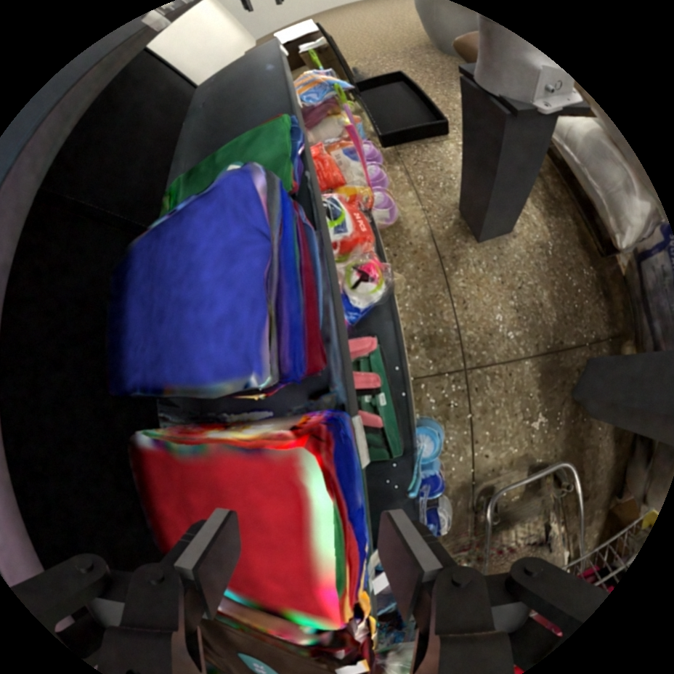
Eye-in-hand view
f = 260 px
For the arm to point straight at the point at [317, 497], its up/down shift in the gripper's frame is 1.6 in down.
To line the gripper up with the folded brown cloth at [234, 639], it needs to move 3.8 in to the left.
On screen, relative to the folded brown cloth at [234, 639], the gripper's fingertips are higher.
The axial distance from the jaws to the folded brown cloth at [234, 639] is 4.6 in.
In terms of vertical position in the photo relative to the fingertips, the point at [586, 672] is further down.
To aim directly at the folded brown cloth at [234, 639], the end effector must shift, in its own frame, down.
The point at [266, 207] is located 9.0 in from the end effector's fingertips.
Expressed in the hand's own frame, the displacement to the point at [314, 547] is 0.1 in to the right, 3.8 in down and 4.5 in forward.
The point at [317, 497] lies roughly 4.7 in from the fingertips.
